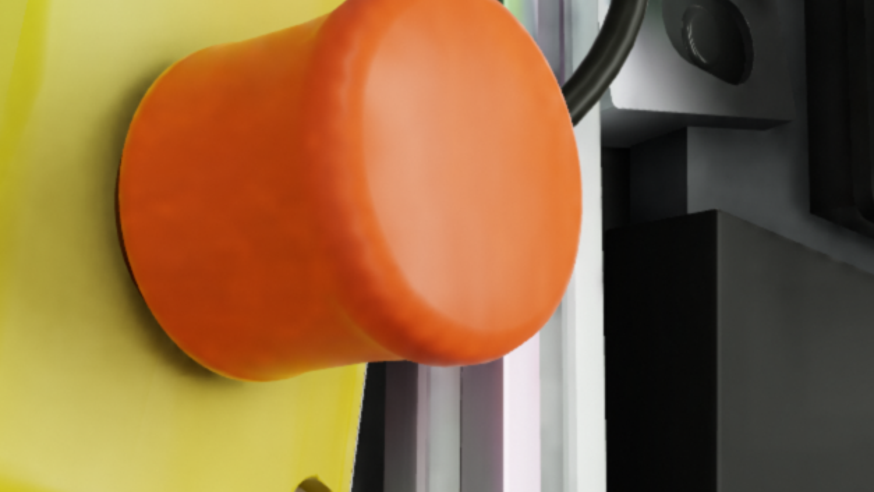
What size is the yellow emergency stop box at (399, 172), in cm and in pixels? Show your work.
Real size ≈ 4.8 cm
Endpoints: (118, 195), (579, 158)
Size in pixels = sqrt((579 - 118)^2 + (195 - 158)^2) = 462 px
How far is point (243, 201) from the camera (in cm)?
16.8
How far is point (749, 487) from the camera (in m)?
0.29
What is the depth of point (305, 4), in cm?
21.3
